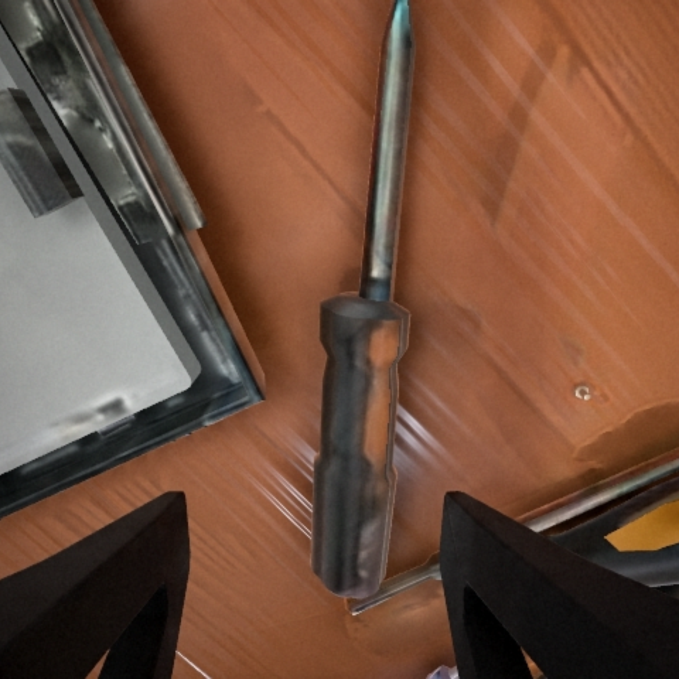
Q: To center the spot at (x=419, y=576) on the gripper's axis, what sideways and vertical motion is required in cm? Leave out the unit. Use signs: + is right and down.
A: (+2.9, +5.5)
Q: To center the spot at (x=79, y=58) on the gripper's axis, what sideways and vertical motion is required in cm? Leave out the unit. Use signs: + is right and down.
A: (-4.3, -7.3)
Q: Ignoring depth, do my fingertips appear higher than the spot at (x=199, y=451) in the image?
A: no
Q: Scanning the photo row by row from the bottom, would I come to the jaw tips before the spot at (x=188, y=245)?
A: yes
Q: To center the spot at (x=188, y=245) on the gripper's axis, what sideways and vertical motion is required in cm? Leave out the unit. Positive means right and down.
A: (-2.5, -3.9)
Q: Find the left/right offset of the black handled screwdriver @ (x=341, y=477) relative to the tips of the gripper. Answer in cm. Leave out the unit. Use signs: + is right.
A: +0.6
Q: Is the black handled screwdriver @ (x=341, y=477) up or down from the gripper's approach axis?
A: down
